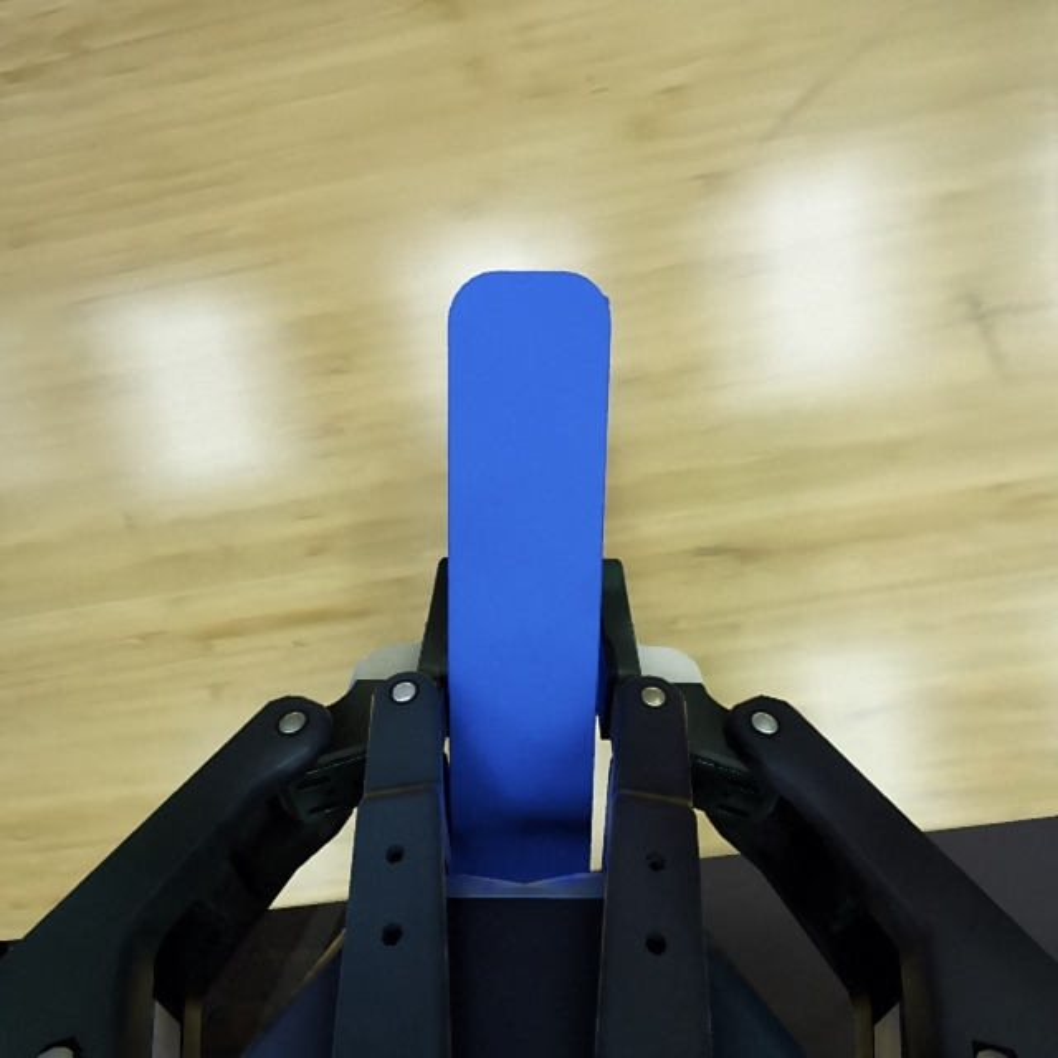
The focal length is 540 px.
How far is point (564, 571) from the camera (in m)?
0.099
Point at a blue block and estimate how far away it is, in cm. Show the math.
Location: (526, 754)
Endpoints: (448, 576), (601, 576)
Apparent span = 601 - 448 = 153 px
Actual span: about 2.8 cm
Distance = focal length * actual span / apparent span = 540 * 2.8 / 153 = 9.9 cm
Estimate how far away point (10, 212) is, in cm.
21.7
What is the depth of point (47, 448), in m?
0.229
